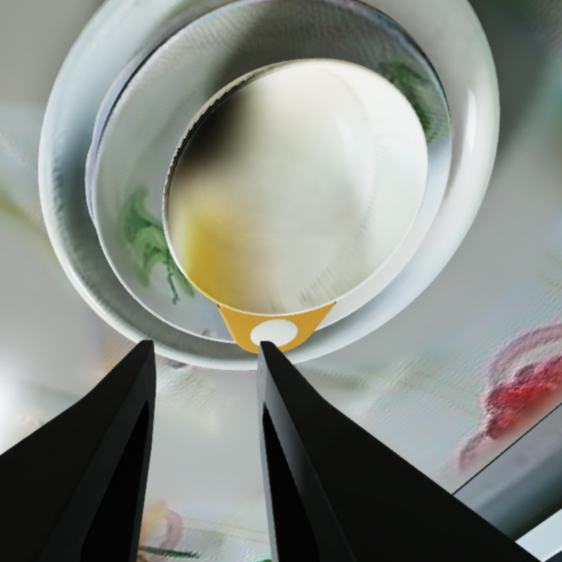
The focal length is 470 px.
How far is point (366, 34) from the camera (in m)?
0.184
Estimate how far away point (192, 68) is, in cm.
18.5
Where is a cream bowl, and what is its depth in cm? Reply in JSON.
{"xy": [255, 227], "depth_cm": 24.0}
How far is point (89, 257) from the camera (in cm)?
22.5
